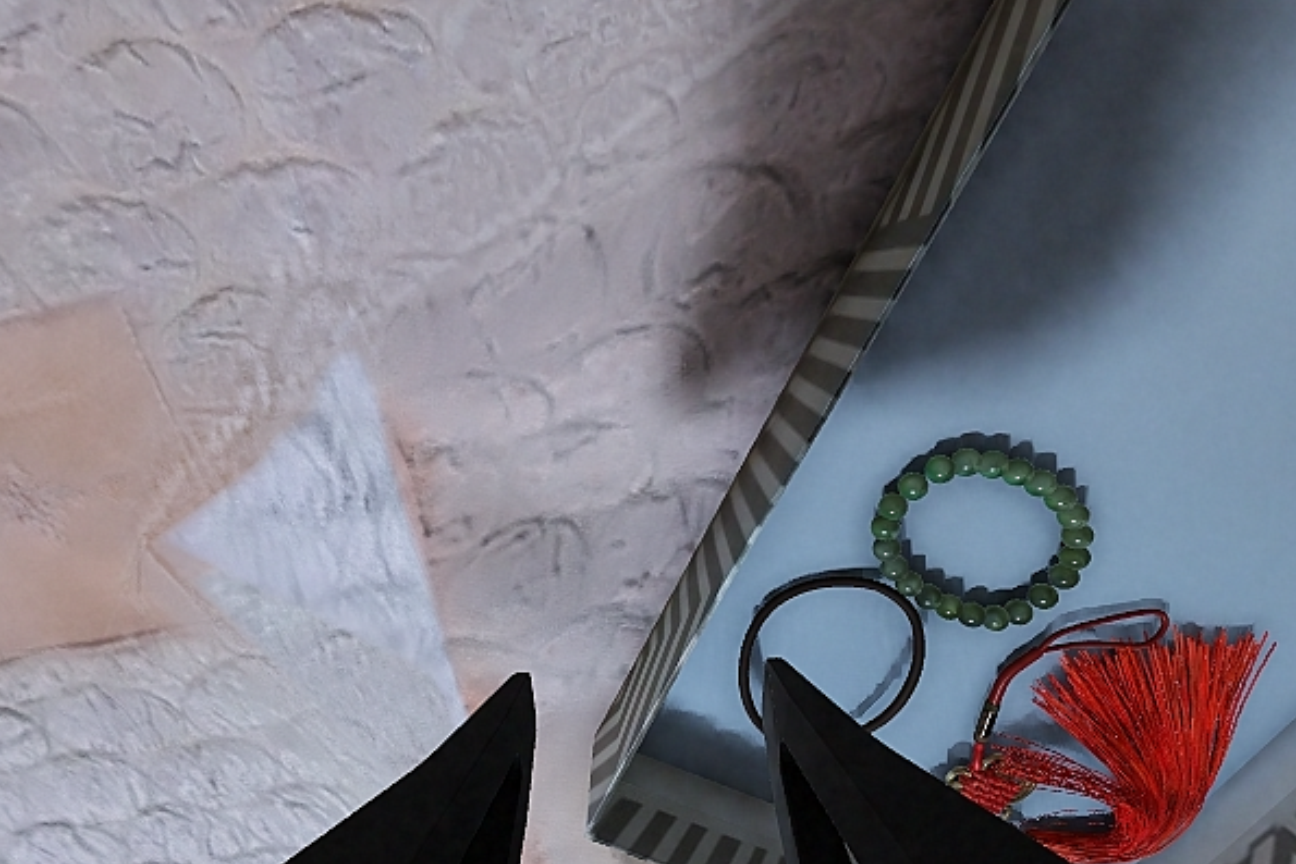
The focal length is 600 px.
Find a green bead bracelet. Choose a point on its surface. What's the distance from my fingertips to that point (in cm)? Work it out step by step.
Where the fingertips would meet: at (647, 693), depth ≈ 11.4 cm
Green bead bracelet: at (979, 616), depth ≈ 18.2 cm
Forward = object depth - fingertip depth = 18.2 - 11.4 = 6.8 cm
Right of the fingertips ≈ 10.1 cm
Down from the fingertips ≈ -0.3 cm
Total distance = sqrt(forward^2 + right^2 + down^2) = sqrt(6.8^2 + 10.1^2 + (-0.3)^2) = 12.2 cm
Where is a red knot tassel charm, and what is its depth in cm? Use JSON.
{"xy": [1186, 784], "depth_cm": 19.8}
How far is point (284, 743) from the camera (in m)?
0.208
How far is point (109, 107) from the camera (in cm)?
13.9
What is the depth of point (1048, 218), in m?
0.150
